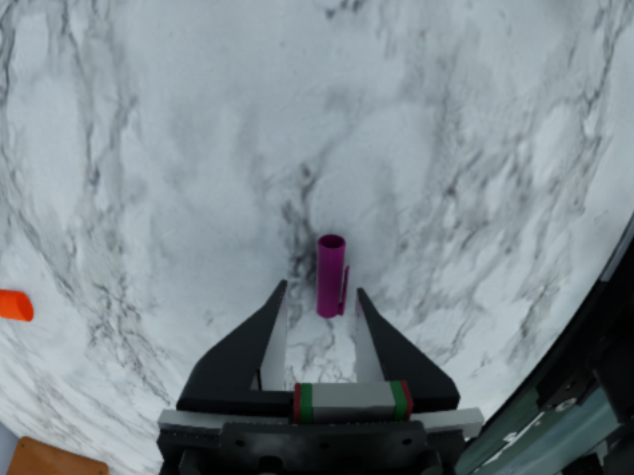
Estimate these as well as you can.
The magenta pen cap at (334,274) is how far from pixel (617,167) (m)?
Somewhere around 0.170 m.

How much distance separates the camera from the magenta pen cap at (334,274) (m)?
Somewhere near 0.159 m.

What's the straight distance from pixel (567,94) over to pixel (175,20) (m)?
They're about 0.167 m apart.

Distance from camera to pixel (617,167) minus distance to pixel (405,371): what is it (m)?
About 0.040 m further away.

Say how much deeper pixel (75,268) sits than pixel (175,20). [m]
0.064 m.

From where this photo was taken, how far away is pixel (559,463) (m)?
Its depth is about 0.484 m.

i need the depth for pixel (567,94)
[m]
Maybe 0.120 m.

